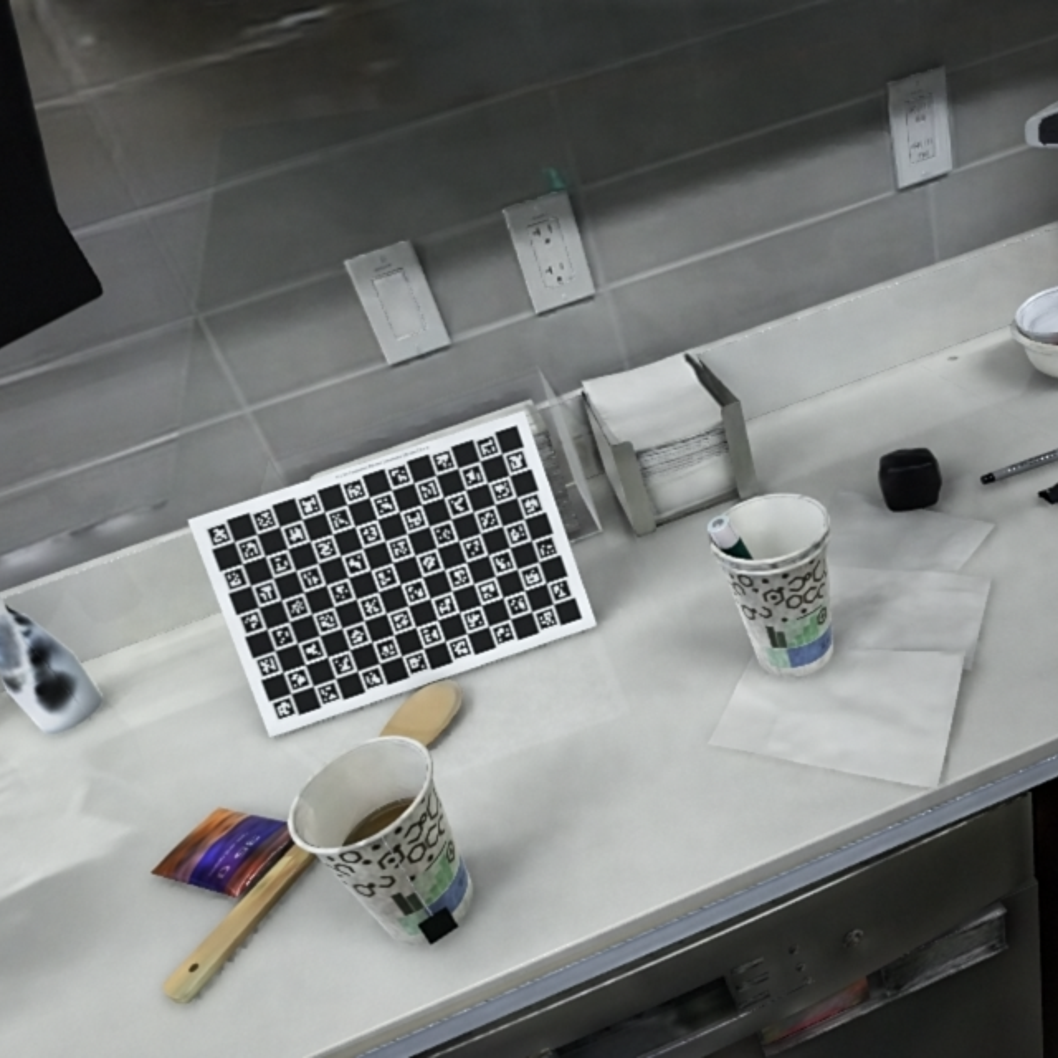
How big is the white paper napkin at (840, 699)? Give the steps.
Actual span ≈ 16.5 cm
Edge pixels: (739, 679), (952, 721)
Span in pixels = √((952 − 739)² + (721 − 679)²) = 217 px
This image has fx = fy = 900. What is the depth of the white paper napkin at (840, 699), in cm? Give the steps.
Distance from the camera = focal length × actual span / span in pixels = 900 × 16.5 / 217 = 68.4 cm
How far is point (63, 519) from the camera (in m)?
0.95
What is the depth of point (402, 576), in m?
0.80
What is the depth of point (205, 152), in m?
0.83
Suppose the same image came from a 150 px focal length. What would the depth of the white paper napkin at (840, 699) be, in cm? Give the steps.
Distance from the camera = focal length × actual span / span in pixels = 150 × 16.5 / 217 = 11.4 cm
